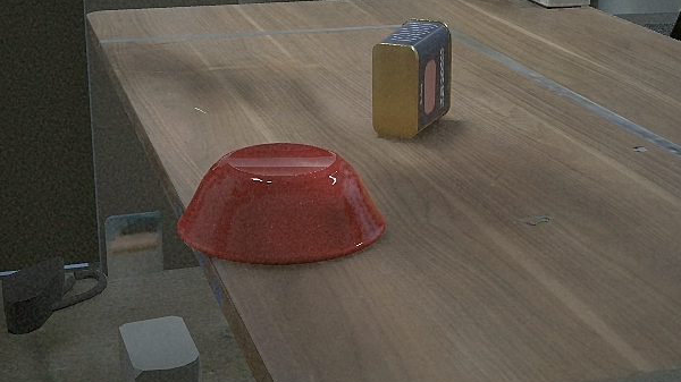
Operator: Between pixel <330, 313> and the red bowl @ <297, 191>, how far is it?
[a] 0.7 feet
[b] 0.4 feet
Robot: [b] 0.4 feet
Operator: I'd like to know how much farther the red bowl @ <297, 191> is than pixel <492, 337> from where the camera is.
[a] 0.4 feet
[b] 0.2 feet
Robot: [a] 0.4 feet
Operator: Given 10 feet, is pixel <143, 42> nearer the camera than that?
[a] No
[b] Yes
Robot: [b] Yes
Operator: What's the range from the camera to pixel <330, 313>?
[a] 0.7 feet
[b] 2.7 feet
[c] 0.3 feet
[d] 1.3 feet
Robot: [b] 2.7 feet
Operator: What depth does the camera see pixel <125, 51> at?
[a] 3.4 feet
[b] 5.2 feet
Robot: [b] 5.2 feet
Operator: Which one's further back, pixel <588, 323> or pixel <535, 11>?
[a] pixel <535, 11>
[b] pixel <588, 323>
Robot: [a] pixel <535, 11>
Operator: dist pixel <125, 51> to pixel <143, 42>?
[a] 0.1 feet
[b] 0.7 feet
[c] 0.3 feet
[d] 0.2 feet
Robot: [d] 0.2 feet
